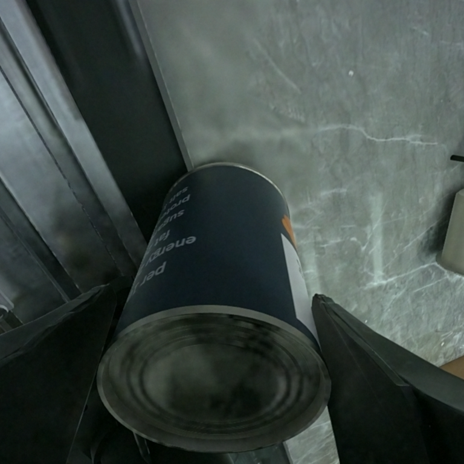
Question: Give the true size of the dark cylindrical container located at column 226, row 316 along its longest axis. Report lengths in centimeters. Round it.
Answer: The maximum extent of the dark cylindrical container located at column 226, row 316 is roughly 12 centimetres.

Question: What would you say the width of the dark cylindrical container located at column 226, row 316 is, in centimeters? Round it.
Answer: The width of the dark cylindrical container located at column 226, row 316 is 7 centimetres.

